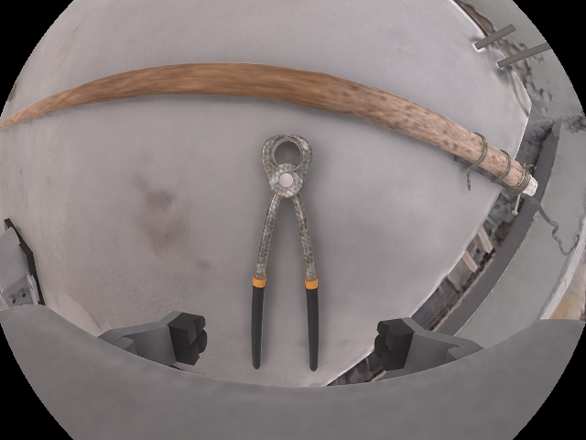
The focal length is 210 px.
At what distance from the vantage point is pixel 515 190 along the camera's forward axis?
0.13 m

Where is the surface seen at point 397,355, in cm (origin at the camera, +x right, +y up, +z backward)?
(4.1, -5.3, -6.5)

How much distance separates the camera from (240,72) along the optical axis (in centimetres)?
10.9

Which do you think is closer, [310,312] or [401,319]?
[401,319]

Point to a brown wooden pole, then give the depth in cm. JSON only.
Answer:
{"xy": [308, 87], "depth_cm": 11.1}

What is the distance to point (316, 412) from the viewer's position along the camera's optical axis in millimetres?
26

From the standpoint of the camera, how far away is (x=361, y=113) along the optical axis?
0.12 metres

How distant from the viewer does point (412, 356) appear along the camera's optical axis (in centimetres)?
6.2

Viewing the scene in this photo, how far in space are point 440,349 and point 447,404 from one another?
42 mm

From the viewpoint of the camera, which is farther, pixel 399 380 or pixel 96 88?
pixel 96 88

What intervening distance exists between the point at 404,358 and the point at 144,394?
0.09 m

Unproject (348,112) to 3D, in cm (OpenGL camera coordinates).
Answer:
(3.5, 6.9, -12.2)

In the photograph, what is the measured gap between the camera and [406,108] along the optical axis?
0.11 metres

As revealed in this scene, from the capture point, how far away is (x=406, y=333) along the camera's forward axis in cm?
6.5

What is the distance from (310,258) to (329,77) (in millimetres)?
119

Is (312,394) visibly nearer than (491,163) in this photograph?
Yes

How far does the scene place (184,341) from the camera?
6.5 cm
